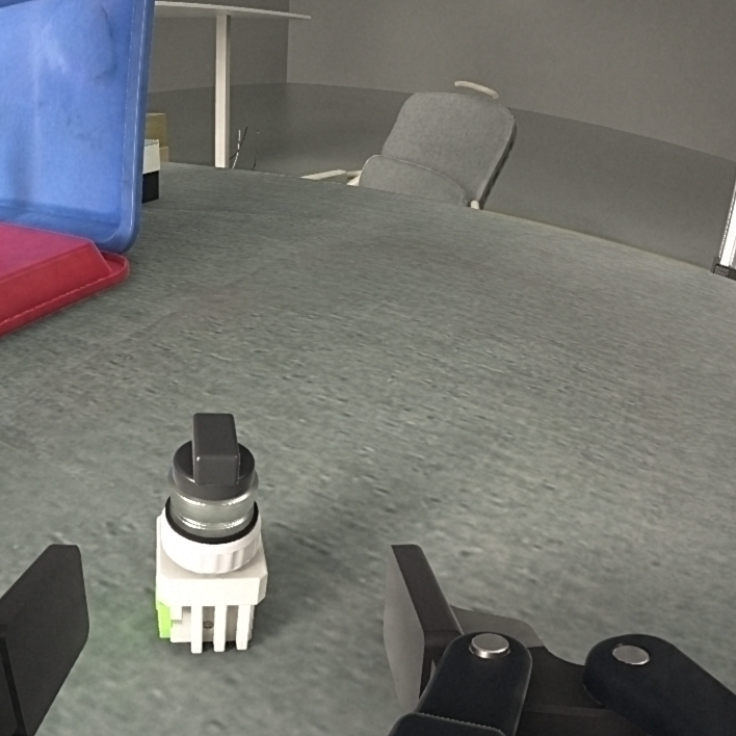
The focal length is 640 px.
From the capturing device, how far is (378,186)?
1333mm

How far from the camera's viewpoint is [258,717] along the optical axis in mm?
160

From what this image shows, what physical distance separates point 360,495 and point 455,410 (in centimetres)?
8.8

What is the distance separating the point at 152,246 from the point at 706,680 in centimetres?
53.0

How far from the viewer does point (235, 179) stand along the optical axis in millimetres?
795

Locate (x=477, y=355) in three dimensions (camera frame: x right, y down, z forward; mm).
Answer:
(66, -8, 385)

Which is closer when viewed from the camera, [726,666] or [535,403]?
[726,666]

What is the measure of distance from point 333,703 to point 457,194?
1.133 meters

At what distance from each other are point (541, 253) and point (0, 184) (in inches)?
21.23

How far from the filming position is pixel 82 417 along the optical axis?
0.937 ft

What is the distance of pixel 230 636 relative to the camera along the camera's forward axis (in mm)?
181

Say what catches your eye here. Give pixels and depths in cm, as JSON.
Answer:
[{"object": "blue tray", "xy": [76, 117], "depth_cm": 48.8}, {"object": "white switch", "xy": [227, 564], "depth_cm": 16.4}]

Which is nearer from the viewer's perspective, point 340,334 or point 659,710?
point 659,710

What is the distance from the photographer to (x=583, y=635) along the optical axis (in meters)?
0.199

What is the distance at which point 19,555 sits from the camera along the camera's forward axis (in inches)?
7.93

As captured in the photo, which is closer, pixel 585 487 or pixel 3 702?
pixel 3 702

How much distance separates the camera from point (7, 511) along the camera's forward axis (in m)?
0.221

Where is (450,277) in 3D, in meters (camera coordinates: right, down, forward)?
(0.066, -0.073, 0.509)
